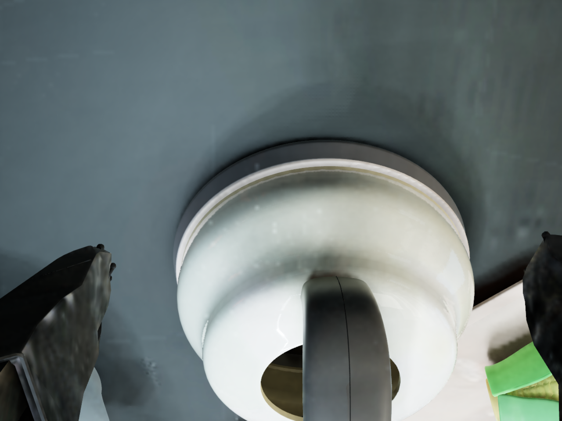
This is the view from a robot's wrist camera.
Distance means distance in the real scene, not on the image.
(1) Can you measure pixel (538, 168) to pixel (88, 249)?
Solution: 8.3 in
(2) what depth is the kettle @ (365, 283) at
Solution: 8.1 in
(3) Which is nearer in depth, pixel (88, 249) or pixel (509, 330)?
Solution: pixel (88, 249)
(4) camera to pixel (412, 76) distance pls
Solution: 9.0 in
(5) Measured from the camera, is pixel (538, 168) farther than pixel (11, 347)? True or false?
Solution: true
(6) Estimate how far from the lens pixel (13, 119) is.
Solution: 9.4 in
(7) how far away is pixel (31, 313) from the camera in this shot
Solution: 3.0 in
